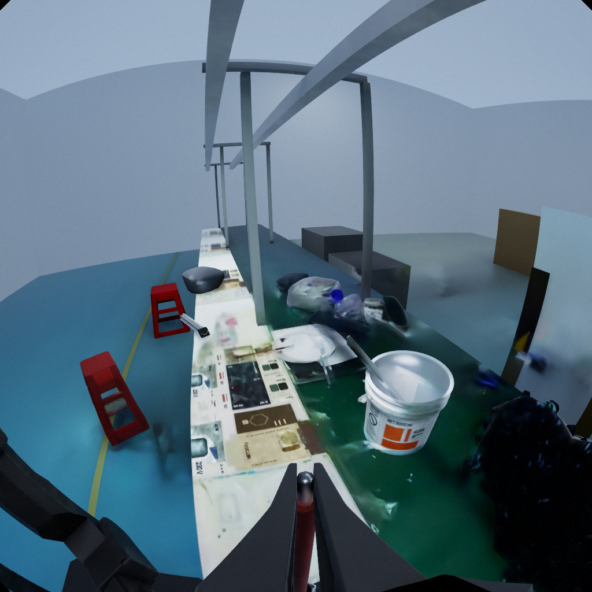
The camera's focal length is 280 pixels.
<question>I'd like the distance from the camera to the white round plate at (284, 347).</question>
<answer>About 1131 mm</answer>
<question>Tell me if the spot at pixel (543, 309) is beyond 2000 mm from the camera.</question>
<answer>Nope</answer>
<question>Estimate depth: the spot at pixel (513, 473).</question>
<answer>About 441 mm</answer>
